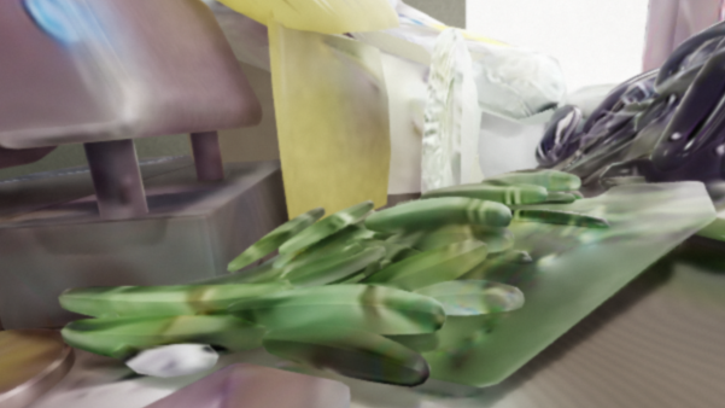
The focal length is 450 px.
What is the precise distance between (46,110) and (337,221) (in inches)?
5.57

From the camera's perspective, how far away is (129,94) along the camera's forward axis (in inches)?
7.38

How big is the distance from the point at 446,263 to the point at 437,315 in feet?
0.16

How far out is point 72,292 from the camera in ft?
0.70

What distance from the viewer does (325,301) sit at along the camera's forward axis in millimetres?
172

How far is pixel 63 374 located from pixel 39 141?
0.341ft

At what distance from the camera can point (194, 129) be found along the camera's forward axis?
269 mm

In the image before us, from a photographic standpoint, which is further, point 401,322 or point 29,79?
point 29,79

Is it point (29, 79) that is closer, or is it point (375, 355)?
point (375, 355)

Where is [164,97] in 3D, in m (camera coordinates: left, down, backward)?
(0.092, -0.047, -0.217)

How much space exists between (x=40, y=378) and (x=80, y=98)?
11.9 cm

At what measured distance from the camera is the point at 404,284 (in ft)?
0.65

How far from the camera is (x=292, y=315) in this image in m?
0.18

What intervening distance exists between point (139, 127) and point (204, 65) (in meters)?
0.13

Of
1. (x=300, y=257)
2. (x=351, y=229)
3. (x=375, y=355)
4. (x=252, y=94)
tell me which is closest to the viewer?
(x=375, y=355)

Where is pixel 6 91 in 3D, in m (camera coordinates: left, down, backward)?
(0.140, -0.042, -0.184)

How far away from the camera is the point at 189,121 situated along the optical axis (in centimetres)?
25.1

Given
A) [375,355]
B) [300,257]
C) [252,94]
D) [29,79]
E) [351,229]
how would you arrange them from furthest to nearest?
[252,94]
[351,229]
[300,257]
[29,79]
[375,355]

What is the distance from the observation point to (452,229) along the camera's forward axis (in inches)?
9.06

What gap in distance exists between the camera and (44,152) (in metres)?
0.44

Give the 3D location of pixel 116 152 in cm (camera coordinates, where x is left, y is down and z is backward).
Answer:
(12.8, -2.4, -23.9)

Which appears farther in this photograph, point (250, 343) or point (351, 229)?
point (351, 229)

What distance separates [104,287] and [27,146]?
0.07 m
